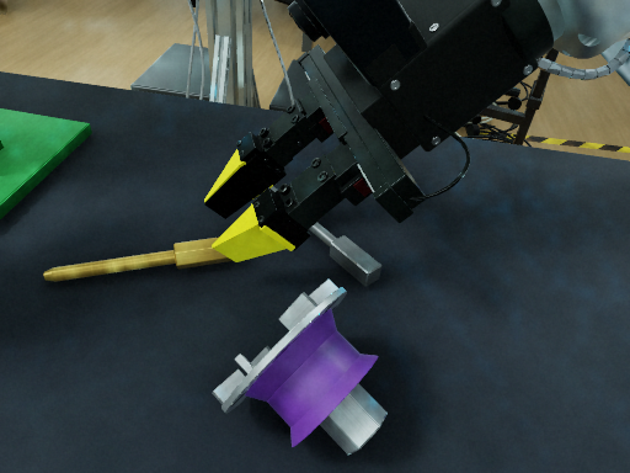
the spot at pixel (370, 373) depth value (centimeters): 24.9
camera-to-desk located at (507, 116) distance (centimeters): 142.6
the pulley located at (303, 365) z distance from camera (centimeters): 19.3
the grey rod located at (345, 246) depth (centimeters): 29.8
the spot at pixel (543, 201) camera distance (centimeters): 37.1
the spot at pixel (279, 456) or the spot at pixel (143, 170) in front: spot at pixel (279, 456)
which nearer the spot at pixel (503, 313) vs the spot at pixel (180, 175): spot at pixel (503, 313)
